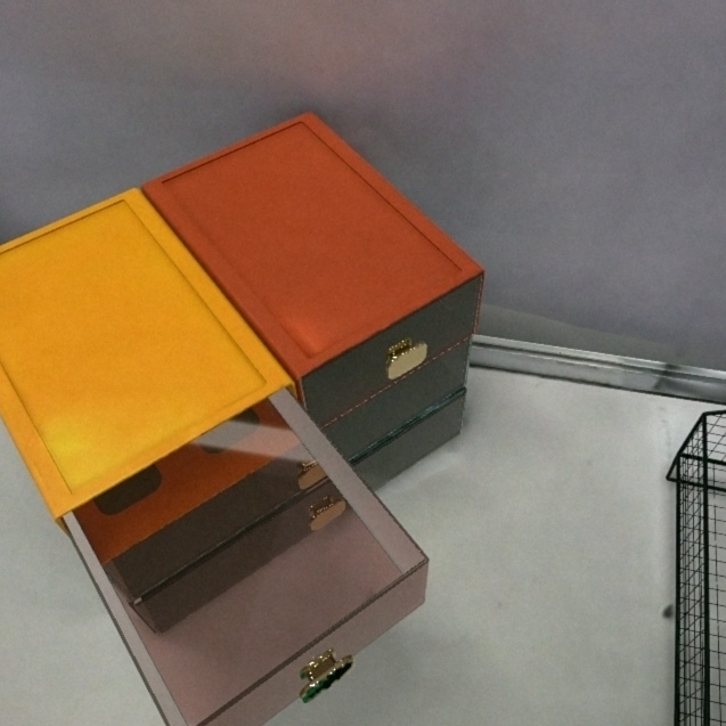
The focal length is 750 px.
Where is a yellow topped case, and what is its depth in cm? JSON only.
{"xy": [166, 518], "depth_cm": 51.5}
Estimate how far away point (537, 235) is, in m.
0.749
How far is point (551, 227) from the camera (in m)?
0.737
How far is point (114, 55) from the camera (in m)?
0.665
